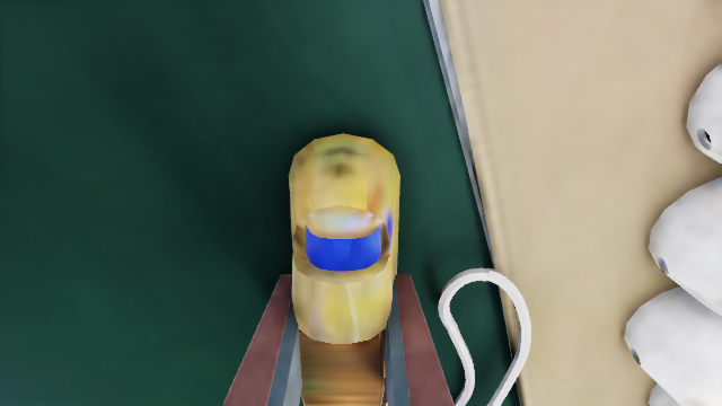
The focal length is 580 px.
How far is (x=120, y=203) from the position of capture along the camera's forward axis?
162 mm

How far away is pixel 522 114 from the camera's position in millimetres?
137

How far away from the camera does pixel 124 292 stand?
0.589ft

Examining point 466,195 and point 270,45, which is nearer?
point 270,45

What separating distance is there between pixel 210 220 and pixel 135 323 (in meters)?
0.049

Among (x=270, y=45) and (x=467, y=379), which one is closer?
(x=270, y=45)

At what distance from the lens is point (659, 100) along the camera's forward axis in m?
0.135

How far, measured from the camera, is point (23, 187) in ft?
0.524

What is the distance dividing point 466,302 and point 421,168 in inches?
1.98

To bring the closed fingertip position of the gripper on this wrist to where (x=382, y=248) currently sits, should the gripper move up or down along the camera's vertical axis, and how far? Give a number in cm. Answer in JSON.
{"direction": "up", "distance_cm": 2.0}

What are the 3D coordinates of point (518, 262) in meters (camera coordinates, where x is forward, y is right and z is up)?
(0.160, 0.043, -0.016)

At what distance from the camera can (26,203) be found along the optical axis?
0.162 m

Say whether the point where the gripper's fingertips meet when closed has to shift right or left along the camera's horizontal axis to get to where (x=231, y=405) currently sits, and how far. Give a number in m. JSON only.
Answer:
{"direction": "left", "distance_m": 0.020}

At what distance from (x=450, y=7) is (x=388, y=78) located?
0.082 ft

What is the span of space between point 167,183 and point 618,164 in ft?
0.387

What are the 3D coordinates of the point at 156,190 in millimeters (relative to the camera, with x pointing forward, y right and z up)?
(160, -56, 4)

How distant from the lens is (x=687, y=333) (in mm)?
153

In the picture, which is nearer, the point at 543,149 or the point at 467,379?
the point at 543,149

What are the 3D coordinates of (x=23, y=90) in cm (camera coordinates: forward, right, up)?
(14.5, -8.4, 2.8)

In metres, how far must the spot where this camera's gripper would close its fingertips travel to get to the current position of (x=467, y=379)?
0.057

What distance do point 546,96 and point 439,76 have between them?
0.026 m

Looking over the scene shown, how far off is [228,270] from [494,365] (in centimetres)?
9.4

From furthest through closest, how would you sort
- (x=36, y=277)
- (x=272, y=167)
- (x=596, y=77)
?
(x=36, y=277) → (x=272, y=167) → (x=596, y=77)

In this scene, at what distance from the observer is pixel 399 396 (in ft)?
0.366

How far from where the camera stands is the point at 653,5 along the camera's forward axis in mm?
124

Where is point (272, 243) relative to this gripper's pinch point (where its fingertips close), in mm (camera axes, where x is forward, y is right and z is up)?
(9, -22, 18)

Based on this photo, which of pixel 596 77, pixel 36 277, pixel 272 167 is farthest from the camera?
pixel 36 277
